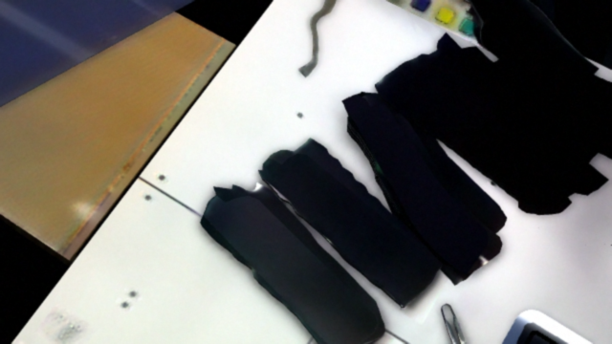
how far is the flat tan board at (108, 116) from the grey wavy strip at (308, 70) in real life
0.35 metres.
How far away does the metal snips at (451, 337) sit from the point where this was shot?
1.07 metres.
What depth does the camera see the grey wavy strip at (308, 70) at?
1.26 metres.
Depth estimate for the flat tan board at (108, 116), please.
1.25 metres.
Estimate the distance from the camera to pixel (1, 328).
1.93 metres.
How far is pixel (2, 212) to the metal snips at (451, 337)?
0.74 metres.
Give the depth of pixel (260, 334) relative to the camera.
1.09 metres.
How far is pixel (38, 295) from where the picture was taken?
1.96 metres.
